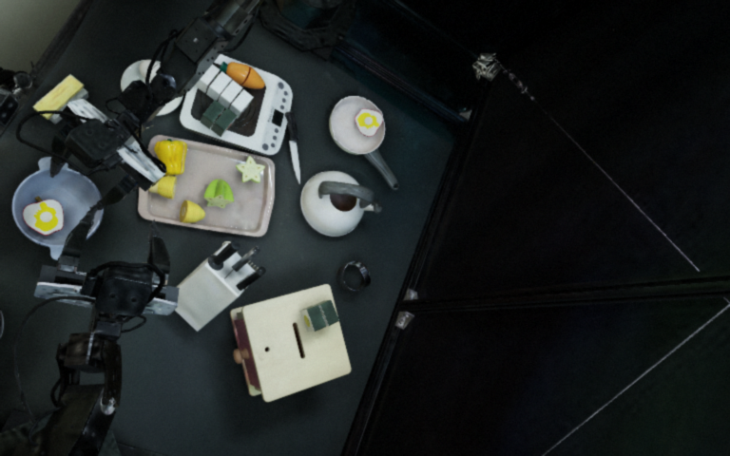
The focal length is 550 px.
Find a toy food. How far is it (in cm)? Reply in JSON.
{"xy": [51, 211], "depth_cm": 83.0}
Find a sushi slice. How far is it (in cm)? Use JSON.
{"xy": [206, 120], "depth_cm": 91.2}
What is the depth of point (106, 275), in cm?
54.4
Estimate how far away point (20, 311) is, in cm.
81.3
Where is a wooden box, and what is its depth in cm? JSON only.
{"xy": [268, 373], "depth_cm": 83.6}
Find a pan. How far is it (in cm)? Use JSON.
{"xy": [347, 124], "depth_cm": 108.7}
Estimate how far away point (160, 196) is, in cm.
92.0
